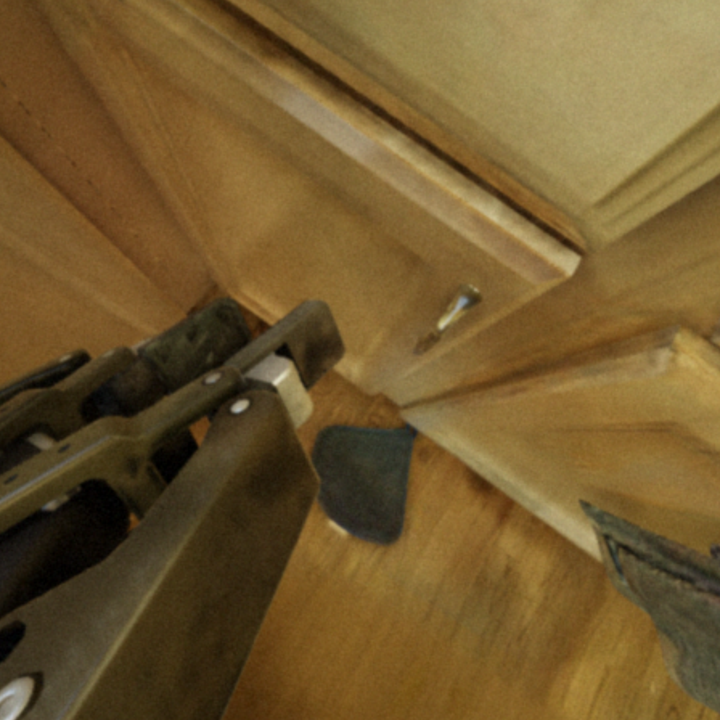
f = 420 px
<question>How much larger is the depth of the cabinet door at pixel (261, 139) than that of pixel (532, 201) in centimeters?</question>
<answer>6.5</answer>
<question>Please compare pixel (15, 110) and the pot holder at pixel (351, 466) and say which is nearer to the camera.</question>
<answer>pixel (15, 110)</answer>
<question>Let me check the distance from pixel (532, 201) to the pot holder at pixel (351, 466). Give it in centimeters.</question>
<answer>72.5</answer>
